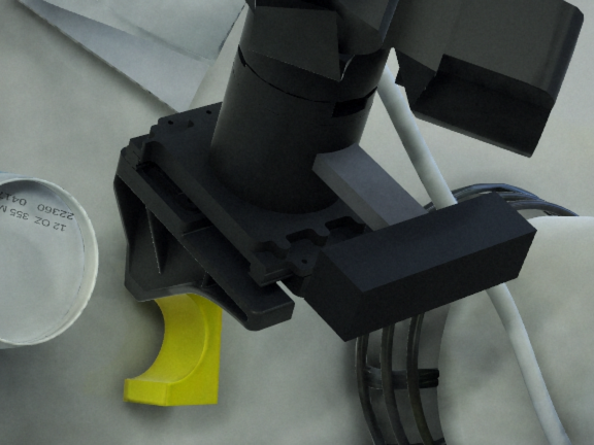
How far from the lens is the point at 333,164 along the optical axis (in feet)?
2.523

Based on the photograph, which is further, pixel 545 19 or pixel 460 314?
pixel 460 314

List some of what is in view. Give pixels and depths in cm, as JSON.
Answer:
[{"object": "white cable", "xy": [514, 333], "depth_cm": 85.9}, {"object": "black wire stand", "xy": [388, 375], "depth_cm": 94.9}, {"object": "yellow arch block", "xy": [191, 336], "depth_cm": 88.4}]

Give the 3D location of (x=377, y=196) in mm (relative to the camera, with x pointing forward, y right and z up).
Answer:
(760, 31, 10)

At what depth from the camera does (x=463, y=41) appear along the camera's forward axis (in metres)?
0.715

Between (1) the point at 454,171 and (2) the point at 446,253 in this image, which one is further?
(1) the point at 454,171

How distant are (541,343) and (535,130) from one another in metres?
0.176

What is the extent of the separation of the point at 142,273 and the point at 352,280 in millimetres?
174

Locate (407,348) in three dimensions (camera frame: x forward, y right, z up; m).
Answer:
(0.942, 0.052, -0.060)

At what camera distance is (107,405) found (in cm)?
88.6

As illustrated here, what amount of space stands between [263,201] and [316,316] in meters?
0.177

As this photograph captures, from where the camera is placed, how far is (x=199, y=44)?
0.846 metres

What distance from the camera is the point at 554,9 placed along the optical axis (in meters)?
0.719

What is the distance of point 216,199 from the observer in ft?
2.577

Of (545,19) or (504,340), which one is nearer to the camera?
(545,19)

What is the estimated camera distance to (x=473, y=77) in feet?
2.380

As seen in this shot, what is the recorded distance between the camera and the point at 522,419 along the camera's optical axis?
89.4cm

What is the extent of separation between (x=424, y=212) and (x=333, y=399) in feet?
0.726
